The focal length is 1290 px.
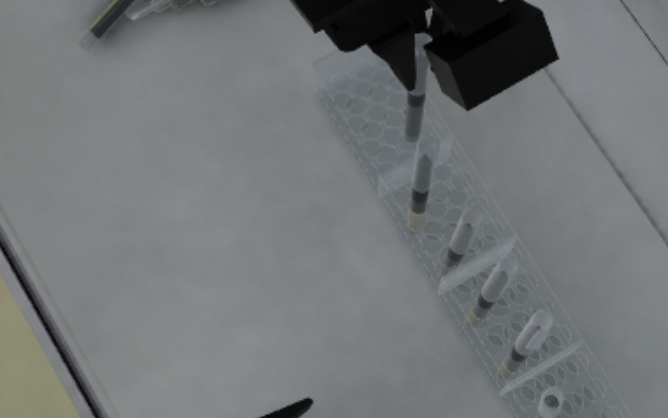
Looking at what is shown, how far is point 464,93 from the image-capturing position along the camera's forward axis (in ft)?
1.604

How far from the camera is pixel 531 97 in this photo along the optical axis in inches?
32.02

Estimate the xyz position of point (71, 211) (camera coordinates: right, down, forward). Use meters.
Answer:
(-0.163, 0.002, 0.804)

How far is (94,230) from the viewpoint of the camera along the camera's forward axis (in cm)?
80.0

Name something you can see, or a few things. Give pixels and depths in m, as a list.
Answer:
- standing pen (531, 332): 0.648 m

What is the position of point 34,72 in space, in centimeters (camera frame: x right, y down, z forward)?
(-19.2, -8.7, 82.7)

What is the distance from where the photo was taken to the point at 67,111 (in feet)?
2.690

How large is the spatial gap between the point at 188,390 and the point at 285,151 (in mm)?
159

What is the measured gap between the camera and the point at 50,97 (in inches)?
32.39

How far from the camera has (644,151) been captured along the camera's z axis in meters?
0.731

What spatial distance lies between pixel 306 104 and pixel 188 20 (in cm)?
9.6

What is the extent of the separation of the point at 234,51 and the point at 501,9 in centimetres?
36.3

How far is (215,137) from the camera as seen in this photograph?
0.813 metres

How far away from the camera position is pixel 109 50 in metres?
0.829
